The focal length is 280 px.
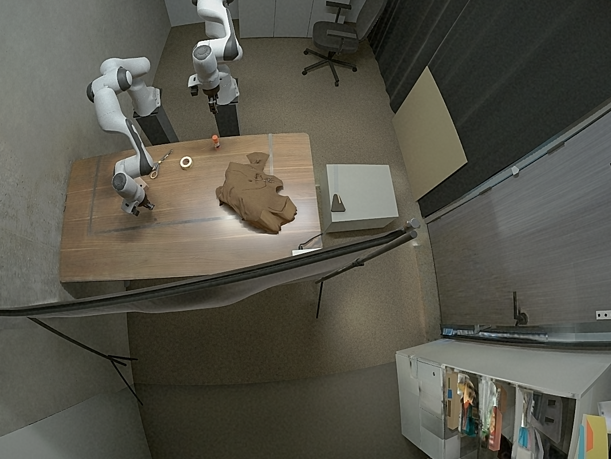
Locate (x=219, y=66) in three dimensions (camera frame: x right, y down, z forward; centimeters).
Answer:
(-45.3, -86.0, 127.1)

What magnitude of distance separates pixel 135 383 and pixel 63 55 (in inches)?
95.11

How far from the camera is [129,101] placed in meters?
2.022

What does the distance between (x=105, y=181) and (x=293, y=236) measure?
1110 mm

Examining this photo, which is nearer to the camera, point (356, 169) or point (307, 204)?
point (307, 204)

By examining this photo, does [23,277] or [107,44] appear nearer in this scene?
[23,277]

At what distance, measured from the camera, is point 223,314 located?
6.631 feet

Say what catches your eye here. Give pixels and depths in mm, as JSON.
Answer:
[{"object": "white rectangular box", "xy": [354, 193], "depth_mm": 2067}, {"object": "crumpled brown cloth", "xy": [252, 207], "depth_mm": 1242}]

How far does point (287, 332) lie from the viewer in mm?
2046

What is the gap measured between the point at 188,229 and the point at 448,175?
1.813 metres

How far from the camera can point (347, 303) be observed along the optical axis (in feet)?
7.086

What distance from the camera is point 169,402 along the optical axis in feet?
5.804

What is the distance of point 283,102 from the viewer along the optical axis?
8.472 ft

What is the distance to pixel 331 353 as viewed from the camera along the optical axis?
6.696ft

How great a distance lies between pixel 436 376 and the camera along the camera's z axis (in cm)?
149.4

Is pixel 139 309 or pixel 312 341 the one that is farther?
pixel 312 341

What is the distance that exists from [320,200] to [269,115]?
979 mm

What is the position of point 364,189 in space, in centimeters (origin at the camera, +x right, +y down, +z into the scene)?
(44.9, -30.3, 208.7)
